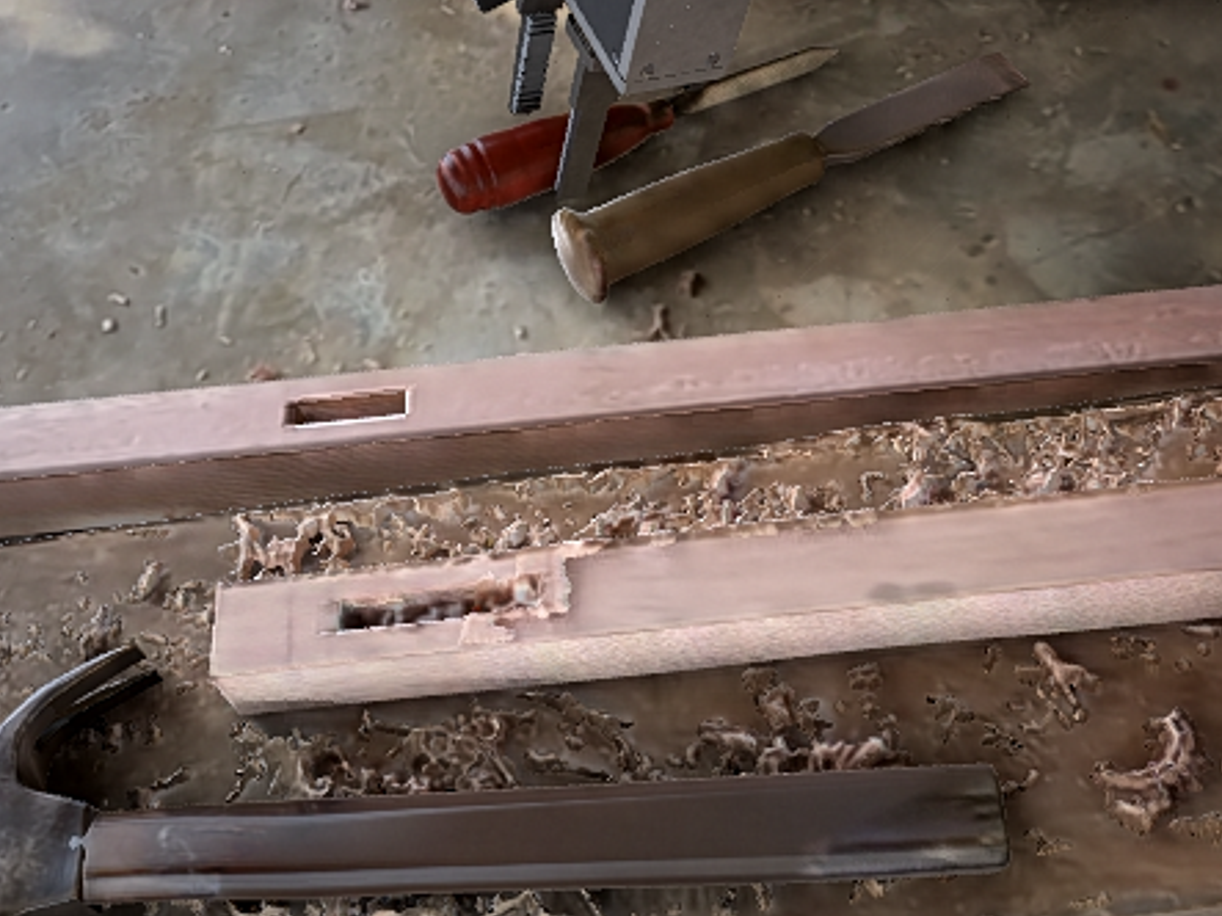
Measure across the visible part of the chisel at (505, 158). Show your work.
Actual span ≈ 3.2 cm
Endpoints: (498, 130), (518, 201)
Span in the image = √((518 − 498)² + (201 − 130)²) = 74 px
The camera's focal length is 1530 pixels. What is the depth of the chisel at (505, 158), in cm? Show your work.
Depth = focal length × actual span / span in the image = 1530 × 3.2 / 74 = 66.2 cm
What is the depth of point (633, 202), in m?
0.64
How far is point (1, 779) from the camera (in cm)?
44.6
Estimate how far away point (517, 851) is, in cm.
42.7
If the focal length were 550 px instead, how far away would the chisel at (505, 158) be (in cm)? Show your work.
Depth = focal length × actual span / span in the image = 550 × 3.2 / 74 = 23.8 cm
